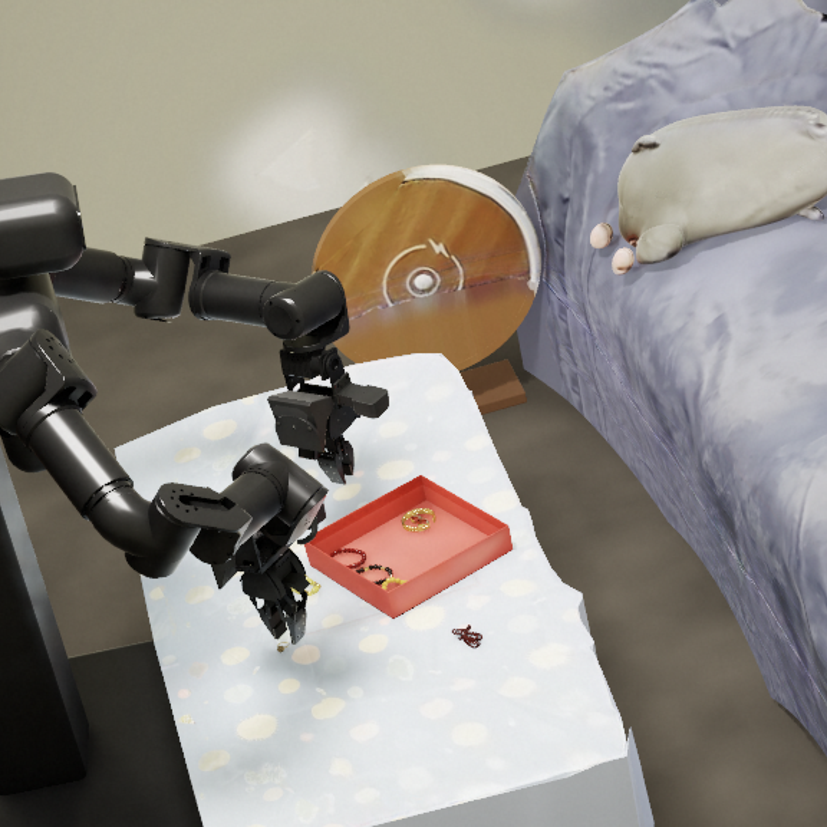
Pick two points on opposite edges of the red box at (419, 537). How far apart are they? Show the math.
Physical span ~ 25.4 cm
Opposite edges: (340, 584), (475, 506)
Span in pixels = sqrt((475 - 340)**2 + (584 - 506)**2) = 156 px
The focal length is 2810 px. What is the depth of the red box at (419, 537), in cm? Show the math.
Distance from the camera = focal length * physical span / span in pixels = 2810 * 25.4 / 156 = 457.5 cm
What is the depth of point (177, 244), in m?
4.485
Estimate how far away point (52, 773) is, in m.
4.443
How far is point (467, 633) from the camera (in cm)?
425.7
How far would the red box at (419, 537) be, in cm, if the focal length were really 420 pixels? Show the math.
Distance from the camera = focal length * physical span / span in pixels = 420 * 25.4 / 156 = 68.4 cm
